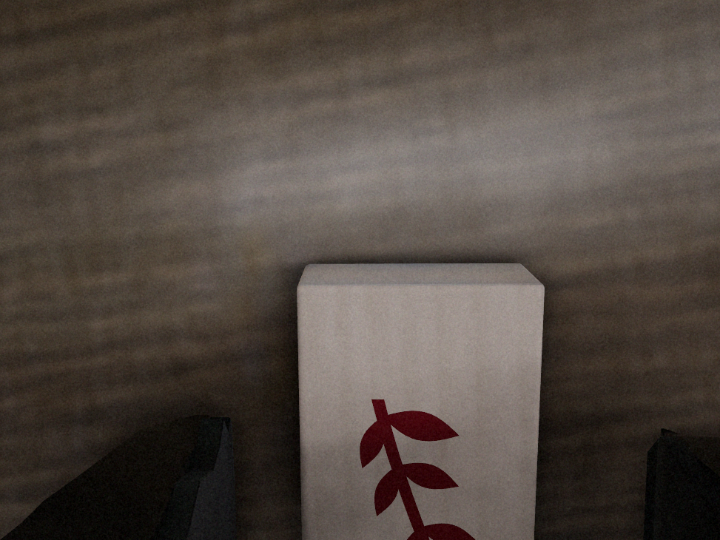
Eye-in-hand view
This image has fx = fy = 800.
Q: Distance of the spot at pixel (377,299) from the lens, in cm? Just the number.
A: 9.2
Q: Could you estimate how far the spot at pixel (368,436) is from the camera, in cm? Just the number.
A: 9.5
Q: Tell me if the wooden cuboid at (396,415) is beyond 20cm from the camera. Yes or no?
A: no
Q: Let me know the depth of the spot at pixel (27,455). Answer in cm. Just the number.
A: 11.1
